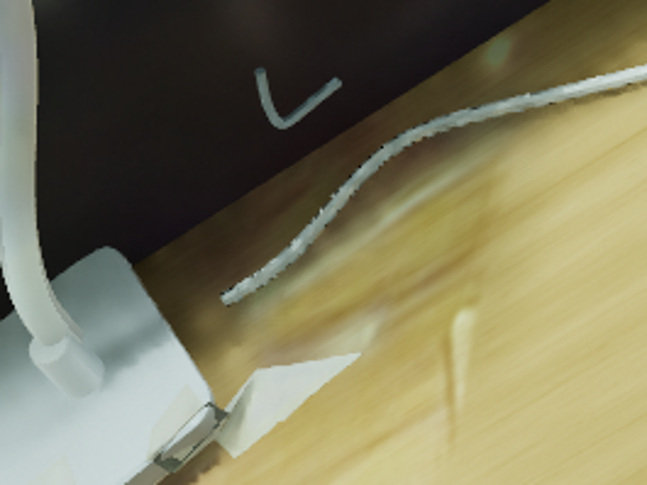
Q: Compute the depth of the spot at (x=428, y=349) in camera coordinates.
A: ~174 centimeters
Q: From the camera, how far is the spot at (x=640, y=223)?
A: ~173 centimeters
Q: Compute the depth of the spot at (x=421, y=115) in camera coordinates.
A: ~179 centimeters
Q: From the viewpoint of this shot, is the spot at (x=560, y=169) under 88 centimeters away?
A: No
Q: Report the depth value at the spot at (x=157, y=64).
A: ~176 centimeters
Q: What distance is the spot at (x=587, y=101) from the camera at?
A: ~176 centimeters
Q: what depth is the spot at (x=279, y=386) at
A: ~176 centimeters
